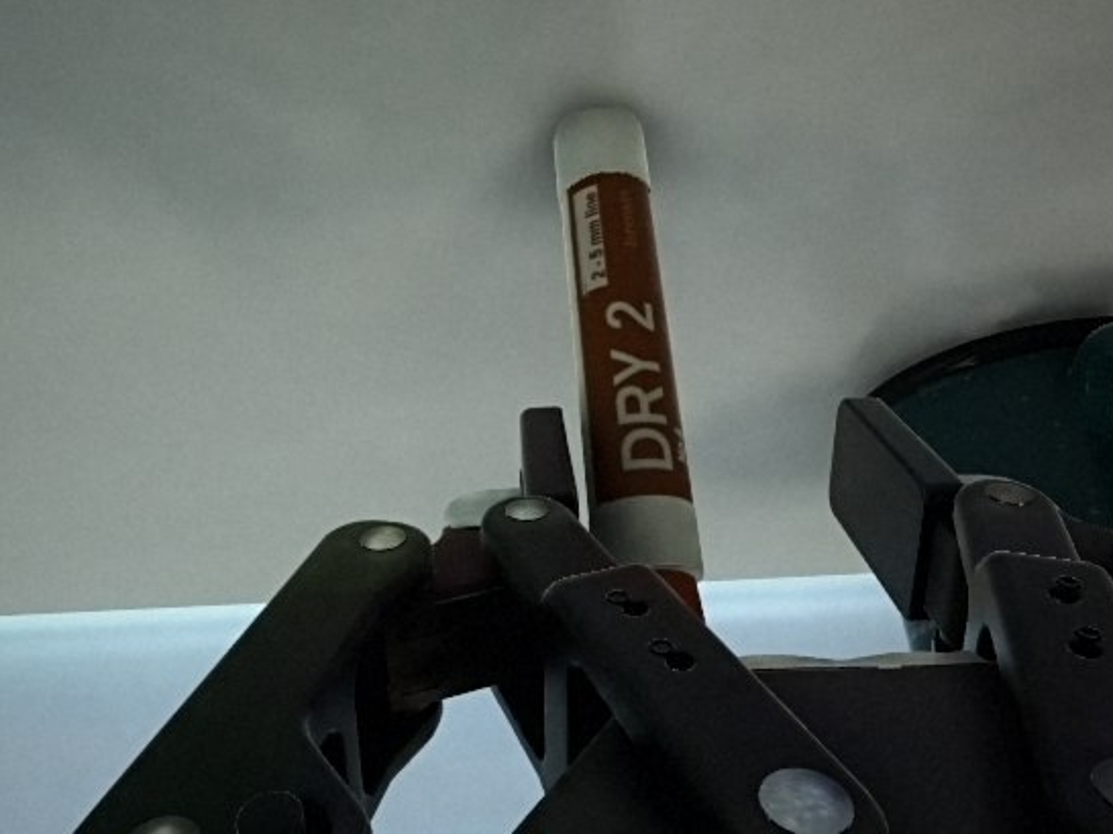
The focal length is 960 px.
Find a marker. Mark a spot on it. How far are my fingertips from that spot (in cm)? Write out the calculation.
Where the fingertips would meet: pixel (693, 448), depth ≈ 17.1 cm
Marker: pixel (600, 143), depth ≈ 17.8 cm
Ahead = object depth − fingertip depth = 17.8 − 17.1 = 0.7 cm
Right of the fingertips ≈ -1.6 cm
Down from the fingertips ≈ -5.6 cm
Distance = √(ahead² + right² + down²) = √(0.7² + (-1.6)² + (-5.6)²) = 5.9 cm
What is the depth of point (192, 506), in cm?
35.4
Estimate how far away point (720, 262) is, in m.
0.233
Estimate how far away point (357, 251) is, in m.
0.221
